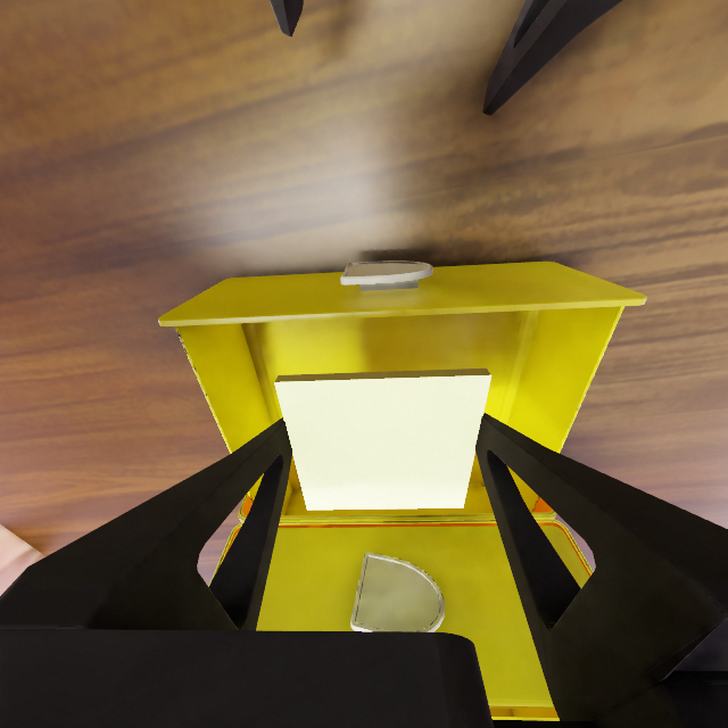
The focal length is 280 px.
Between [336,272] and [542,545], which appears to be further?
[336,272]

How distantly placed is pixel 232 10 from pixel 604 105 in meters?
0.161

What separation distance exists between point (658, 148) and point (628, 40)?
0.046 meters

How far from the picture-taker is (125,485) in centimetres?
27.0

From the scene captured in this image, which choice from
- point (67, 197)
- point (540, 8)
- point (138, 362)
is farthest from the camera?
point (138, 362)

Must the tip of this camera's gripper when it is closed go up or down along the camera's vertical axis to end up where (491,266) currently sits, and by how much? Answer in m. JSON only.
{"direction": "up", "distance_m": 0.078}

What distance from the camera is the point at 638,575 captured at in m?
0.047

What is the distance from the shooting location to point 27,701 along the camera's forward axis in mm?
33

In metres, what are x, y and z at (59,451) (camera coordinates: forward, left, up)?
(0.247, 0.268, -0.077)

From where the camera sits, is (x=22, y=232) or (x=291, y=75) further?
(x=22, y=232)

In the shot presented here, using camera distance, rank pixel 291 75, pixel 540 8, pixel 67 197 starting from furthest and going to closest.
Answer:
pixel 67 197 → pixel 291 75 → pixel 540 8

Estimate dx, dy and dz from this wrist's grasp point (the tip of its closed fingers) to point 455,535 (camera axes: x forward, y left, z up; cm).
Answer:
(3.6, -4.3, -6.8)

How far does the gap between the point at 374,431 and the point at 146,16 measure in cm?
19.0

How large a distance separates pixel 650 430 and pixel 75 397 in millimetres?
447

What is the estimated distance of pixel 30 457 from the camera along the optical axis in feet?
0.828

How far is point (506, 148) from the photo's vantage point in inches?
5.18

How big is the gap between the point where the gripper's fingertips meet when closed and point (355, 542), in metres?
0.081

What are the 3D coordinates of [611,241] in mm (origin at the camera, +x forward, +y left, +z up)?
(151, -134, 66)

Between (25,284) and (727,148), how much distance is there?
1.248 ft

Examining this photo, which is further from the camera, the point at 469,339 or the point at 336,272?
the point at 469,339

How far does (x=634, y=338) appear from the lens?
7.08 inches

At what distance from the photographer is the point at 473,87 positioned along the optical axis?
121mm

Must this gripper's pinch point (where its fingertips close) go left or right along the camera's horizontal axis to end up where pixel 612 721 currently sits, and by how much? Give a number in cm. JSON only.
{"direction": "right", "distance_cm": 4.0}

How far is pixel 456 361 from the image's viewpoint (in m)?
0.187

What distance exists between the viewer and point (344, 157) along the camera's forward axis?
0.135 meters

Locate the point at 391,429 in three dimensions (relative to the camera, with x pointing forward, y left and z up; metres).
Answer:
(0.111, -0.011, -0.026)

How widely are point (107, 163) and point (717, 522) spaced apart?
0.564 m
